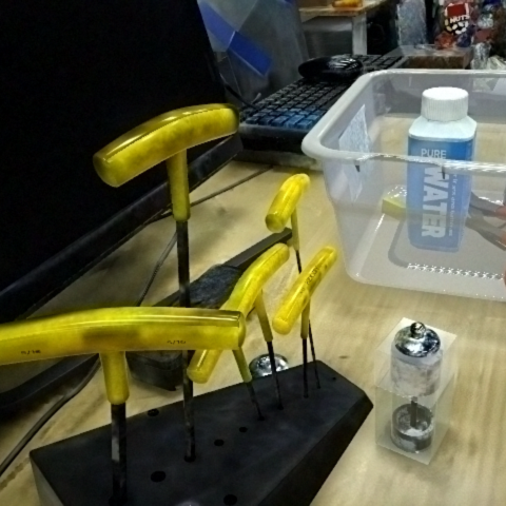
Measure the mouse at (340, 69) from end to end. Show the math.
True size ≈ 10.3 cm
Edges: (298, 69), (363, 69)
Size in pixels = 363 - 298 = 65 px
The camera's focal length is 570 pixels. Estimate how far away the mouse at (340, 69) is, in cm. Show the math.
Distance from the camera = focal length × true size / size in pixels = 570 × 10.3 / 65 = 90.3 cm
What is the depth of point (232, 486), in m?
0.303
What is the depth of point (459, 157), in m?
0.499
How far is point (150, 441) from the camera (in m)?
0.329
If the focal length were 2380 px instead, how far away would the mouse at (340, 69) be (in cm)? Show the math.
Distance from the camera = focal length × true size / size in pixels = 2380 × 10.3 / 65 = 377.1 cm
